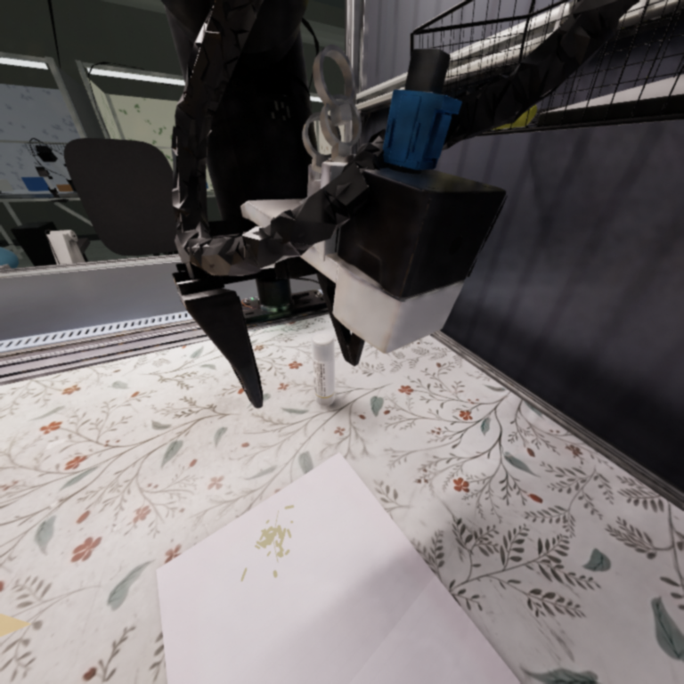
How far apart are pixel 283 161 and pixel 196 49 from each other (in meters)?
0.043

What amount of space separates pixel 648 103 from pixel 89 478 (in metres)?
0.484

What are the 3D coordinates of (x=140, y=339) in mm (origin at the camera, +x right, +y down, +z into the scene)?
(-347, -4, 441)

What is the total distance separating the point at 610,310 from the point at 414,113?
381 mm

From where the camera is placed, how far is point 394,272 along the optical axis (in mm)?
63

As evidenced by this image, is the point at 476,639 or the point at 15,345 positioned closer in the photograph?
the point at 476,639

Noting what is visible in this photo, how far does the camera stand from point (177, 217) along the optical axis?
0.291 feet

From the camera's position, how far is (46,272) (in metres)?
0.686

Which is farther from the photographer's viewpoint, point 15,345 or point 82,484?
point 15,345

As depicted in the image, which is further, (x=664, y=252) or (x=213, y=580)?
(x=664, y=252)

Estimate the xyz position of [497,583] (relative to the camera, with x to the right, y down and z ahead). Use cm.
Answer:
(11.0, 17.1, 18.1)

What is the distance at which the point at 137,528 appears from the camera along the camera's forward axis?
0.207 m

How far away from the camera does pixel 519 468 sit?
0.252m

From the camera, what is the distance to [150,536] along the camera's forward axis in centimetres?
20.3

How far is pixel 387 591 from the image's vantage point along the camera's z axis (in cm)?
17.5

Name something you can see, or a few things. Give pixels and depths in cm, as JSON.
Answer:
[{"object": "white glue stick", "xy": [321, 370], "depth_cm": 28.2}, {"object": "black wire basket", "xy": [674, 118], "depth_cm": 13.0}, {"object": "glue stick cap", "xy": [326, 345], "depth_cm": 26.4}]

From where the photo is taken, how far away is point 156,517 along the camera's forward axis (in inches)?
8.40

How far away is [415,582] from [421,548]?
0.023 metres
